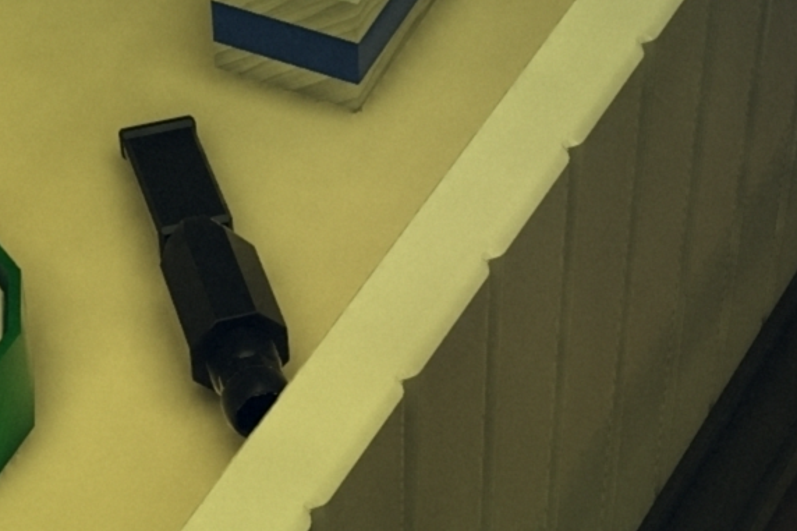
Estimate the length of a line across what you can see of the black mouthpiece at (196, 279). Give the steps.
True span: about 2.1 cm
Endpoints: (163, 291), (258, 257)
Span in pixels = sqrt((258 - 163)^2 + (291 - 257)^2) = 101 px
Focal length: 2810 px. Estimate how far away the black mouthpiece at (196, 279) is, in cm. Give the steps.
Distance = focal length * true span / span in pixels = 2810 * 2.1 / 101 = 58.4 cm
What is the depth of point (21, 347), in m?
0.546
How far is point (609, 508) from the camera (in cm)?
55.7
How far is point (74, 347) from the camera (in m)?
0.579
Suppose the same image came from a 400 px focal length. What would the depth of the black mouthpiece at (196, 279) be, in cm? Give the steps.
Distance = focal length * true span / span in pixels = 400 * 2.1 / 101 = 8.3 cm
